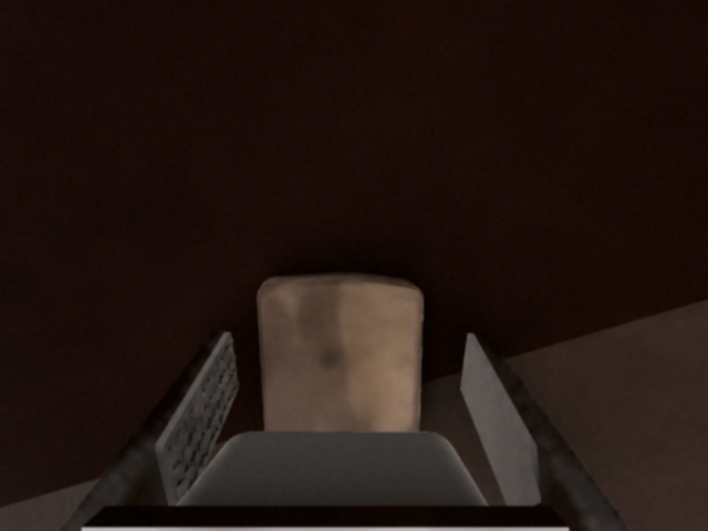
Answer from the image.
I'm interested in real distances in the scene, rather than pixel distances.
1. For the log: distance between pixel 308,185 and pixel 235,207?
~0.029 m
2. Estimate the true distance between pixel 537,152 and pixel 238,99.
~0.111 m
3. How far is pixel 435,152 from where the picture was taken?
~0.137 m
